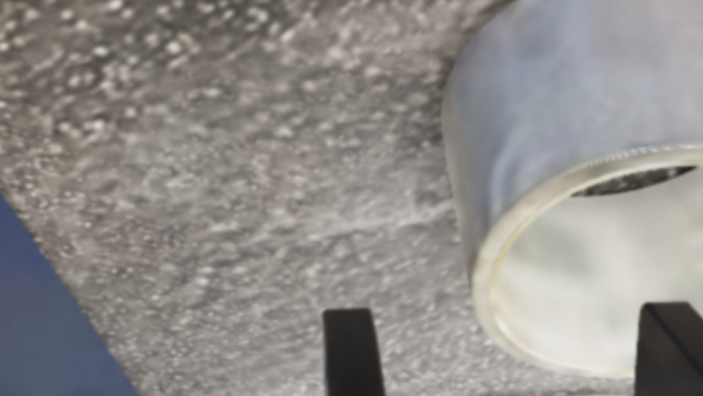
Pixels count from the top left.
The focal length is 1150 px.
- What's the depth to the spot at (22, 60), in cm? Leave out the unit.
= 24.7
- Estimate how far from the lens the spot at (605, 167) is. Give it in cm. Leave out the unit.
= 20.8
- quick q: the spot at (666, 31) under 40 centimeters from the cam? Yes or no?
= yes
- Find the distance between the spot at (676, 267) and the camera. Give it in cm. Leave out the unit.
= 27.7
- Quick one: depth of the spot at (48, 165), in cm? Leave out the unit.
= 27.6
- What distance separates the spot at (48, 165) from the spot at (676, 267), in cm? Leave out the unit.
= 15.3
